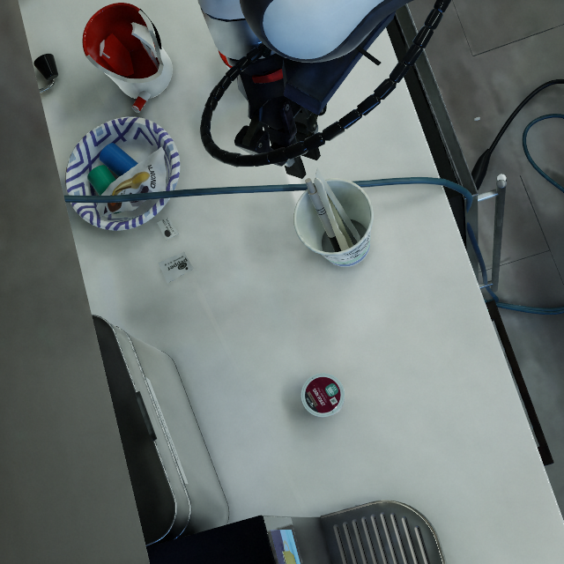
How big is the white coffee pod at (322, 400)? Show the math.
True size ≈ 5.0 cm
Edges: (322, 372), (322, 416)
Size in the image = 416 - 372 = 44 px
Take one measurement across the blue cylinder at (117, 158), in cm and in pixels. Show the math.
True size ≈ 3.0 cm
Edges: (109, 169), (124, 151)
Size in the image = √((124 - 109)² + (169 - 151)²) = 23 px
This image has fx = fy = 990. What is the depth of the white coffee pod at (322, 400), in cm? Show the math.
Distance from the camera = focal length · true size / size in the image = 990 · 5.0 / 44 = 112.5 cm
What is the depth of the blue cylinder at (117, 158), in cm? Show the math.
Distance from the camera = focal length · true size / size in the image = 990 · 3.0 / 23 = 129.1 cm
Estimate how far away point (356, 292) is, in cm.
118.8
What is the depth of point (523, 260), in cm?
202.7
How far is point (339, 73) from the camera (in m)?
0.852
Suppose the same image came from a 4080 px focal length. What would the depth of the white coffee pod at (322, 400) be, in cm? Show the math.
Distance from the camera = focal length · true size / size in the image = 4080 · 5.0 / 44 = 463.6 cm
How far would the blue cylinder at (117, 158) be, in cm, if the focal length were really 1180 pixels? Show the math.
Distance from the camera = focal length · true size / size in the image = 1180 · 3.0 / 23 = 153.9 cm
